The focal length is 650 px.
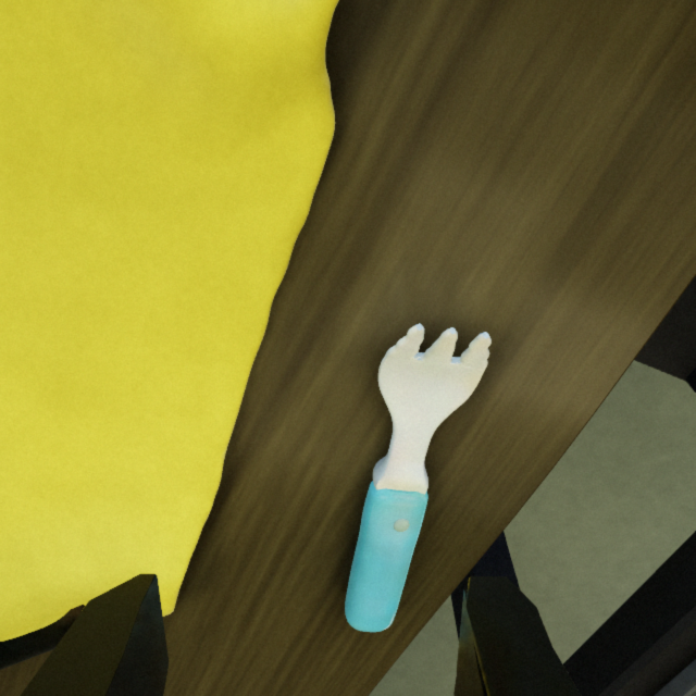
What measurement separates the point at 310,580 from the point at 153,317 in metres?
0.09

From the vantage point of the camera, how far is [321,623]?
194 millimetres

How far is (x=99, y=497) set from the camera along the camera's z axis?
0.537 feet

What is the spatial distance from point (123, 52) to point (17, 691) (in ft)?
0.66

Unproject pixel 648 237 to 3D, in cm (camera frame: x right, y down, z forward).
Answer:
(6.1, -2.2, 13.2)

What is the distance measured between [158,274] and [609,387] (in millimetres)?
104

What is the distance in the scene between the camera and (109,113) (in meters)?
0.12

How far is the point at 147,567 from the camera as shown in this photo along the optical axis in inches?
6.48

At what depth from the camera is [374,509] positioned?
15.9 centimetres

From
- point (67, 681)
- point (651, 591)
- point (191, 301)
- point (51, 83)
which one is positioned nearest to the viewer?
point (67, 681)

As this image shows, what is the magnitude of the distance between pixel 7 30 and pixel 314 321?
0.08 m

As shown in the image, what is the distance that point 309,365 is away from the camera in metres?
0.15

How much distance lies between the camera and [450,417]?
0.15 m

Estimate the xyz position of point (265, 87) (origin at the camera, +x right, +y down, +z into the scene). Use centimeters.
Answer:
(-1.4, -4.4, 11.0)

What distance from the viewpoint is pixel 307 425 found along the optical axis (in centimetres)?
15.6

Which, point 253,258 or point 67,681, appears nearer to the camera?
point 67,681
